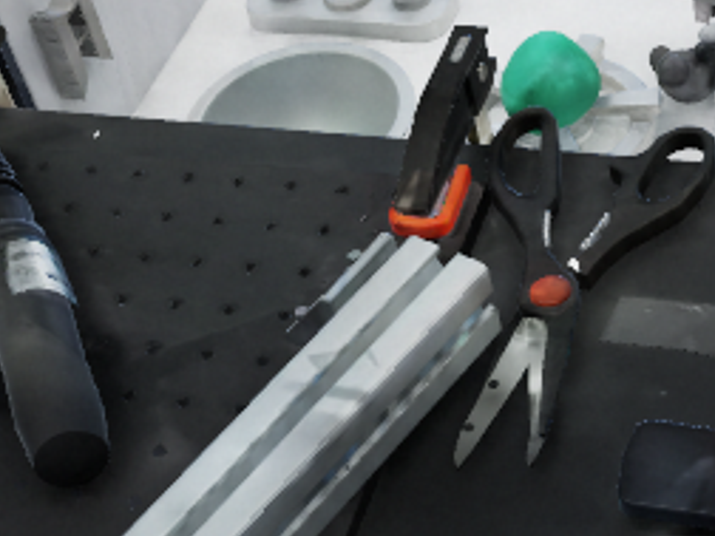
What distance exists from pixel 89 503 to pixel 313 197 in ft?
0.586

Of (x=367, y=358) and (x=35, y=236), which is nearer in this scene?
(x=367, y=358)

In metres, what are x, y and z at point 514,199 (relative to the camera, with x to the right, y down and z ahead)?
(0.067, -0.029, 0.779)

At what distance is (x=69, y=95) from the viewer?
4.014 feet

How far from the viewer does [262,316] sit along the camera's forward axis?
76.0cm

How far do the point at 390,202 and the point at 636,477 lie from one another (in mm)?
193

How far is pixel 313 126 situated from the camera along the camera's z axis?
134.0cm

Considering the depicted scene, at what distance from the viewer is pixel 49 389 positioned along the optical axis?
70.7 centimetres

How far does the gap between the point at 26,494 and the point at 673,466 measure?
25.3cm

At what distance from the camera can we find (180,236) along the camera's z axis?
0.806 metres

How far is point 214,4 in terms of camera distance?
139.2 cm

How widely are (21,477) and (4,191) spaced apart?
0.148 m

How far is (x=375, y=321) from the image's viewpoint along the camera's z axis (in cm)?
70.1

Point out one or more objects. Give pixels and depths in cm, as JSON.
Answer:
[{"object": "green plush", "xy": [568, 75], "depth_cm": 114.4}, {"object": "scissors", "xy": [546, 296], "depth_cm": 73.0}, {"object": "black cylinder", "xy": [55, 355], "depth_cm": 72.4}]

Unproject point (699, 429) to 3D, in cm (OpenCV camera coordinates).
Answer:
(12.5, 5.9, 66.5)

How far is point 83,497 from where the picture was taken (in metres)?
0.710

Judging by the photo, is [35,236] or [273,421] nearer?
[273,421]

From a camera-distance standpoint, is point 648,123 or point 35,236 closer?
point 35,236
